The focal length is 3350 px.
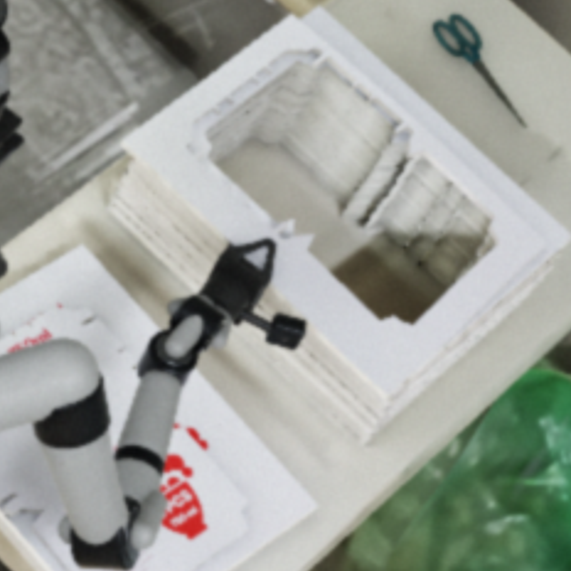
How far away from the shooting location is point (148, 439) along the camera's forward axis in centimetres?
399.8

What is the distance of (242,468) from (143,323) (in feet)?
0.78

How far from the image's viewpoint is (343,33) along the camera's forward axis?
14.873 ft

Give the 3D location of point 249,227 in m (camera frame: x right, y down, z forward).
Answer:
(-0.045, -0.074, 4.263)

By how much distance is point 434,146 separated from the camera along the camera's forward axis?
445.0 cm

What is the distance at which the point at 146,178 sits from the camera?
4.38m

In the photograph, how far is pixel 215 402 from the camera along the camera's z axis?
14.137 ft

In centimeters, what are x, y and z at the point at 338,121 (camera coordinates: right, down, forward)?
(7.1, -22.1, 453.5)

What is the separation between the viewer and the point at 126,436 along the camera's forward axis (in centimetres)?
400.5

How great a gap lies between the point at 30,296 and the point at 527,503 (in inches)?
35.64

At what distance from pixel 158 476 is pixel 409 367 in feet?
1.35

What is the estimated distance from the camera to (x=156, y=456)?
3991 mm

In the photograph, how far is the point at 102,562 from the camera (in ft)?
12.72

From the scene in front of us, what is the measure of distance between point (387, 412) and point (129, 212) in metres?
0.44

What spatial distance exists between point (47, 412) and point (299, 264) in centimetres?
64.2

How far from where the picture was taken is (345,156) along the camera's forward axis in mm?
4561

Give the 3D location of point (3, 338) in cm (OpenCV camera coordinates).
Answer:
(-35.7, 6.7, 423.9)
